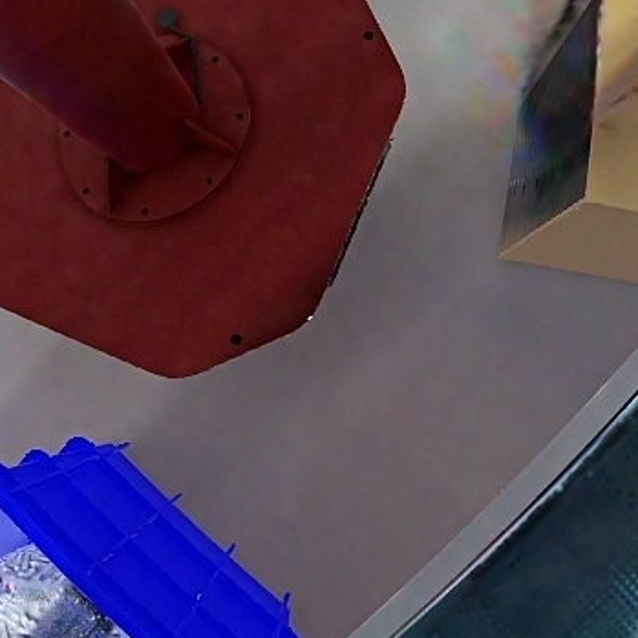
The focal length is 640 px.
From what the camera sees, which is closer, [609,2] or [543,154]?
[609,2]

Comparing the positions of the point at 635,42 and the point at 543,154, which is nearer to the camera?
the point at 635,42

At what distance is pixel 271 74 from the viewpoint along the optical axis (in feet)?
2.48

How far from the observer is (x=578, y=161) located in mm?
598

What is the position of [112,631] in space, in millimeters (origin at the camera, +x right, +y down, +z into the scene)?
(-271, 391, 716)

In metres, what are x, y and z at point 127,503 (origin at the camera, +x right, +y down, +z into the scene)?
(-0.269, 0.250, 0.828)

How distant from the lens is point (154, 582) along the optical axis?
27.46 inches

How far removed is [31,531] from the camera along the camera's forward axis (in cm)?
57.4

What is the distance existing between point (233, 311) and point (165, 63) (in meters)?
0.29

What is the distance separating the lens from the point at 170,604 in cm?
68.1

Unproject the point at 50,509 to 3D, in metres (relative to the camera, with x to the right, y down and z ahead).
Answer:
(-0.306, 0.206, 0.653)

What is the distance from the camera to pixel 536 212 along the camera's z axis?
74.6 centimetres

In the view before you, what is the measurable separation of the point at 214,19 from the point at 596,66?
0.47 metres

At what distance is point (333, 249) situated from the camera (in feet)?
2.43

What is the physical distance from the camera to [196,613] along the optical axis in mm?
705

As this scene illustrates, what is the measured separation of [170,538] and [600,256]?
2.318 feet

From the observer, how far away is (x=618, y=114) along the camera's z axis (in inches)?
22.01

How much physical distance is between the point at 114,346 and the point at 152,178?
0.683 feet

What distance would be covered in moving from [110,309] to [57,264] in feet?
0.32

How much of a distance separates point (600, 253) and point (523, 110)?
280mm
